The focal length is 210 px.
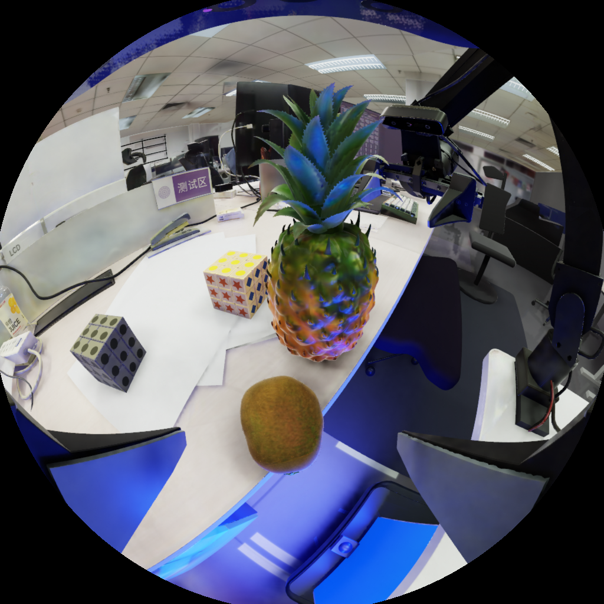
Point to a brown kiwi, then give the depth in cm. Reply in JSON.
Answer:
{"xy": [291, 409], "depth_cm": 11.2}

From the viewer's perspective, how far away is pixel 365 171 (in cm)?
23.1

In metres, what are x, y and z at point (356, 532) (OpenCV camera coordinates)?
(0.167, 0.705, 0.362)

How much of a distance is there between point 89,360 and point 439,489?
24.8cm

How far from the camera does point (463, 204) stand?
6.96 inches

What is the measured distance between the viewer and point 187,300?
27.3 centimetres

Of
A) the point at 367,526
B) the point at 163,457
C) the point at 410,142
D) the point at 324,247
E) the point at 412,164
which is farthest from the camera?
the point at 367,526

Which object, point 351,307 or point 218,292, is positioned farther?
point 218,292

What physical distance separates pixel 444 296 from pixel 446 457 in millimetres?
902

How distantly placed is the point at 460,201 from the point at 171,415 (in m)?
0.368

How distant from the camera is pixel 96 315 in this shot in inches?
6.33

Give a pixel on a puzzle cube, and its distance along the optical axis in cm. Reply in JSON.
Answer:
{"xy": [109, 341], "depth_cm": 14.1}

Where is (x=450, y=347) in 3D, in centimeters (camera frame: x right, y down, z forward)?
(46.6, 14.3, 54.5)

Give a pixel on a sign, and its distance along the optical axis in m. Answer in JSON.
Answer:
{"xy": [179, 186], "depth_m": 0.465}

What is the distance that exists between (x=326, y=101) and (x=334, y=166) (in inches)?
1.66

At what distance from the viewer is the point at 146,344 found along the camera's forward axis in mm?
208

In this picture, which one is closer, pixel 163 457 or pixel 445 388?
pixel 163 457

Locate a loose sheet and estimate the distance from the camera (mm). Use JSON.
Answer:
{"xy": [235, 242], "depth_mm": 426}

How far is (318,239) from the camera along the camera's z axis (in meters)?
0.138

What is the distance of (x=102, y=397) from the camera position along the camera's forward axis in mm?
144

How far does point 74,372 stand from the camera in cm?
15.5
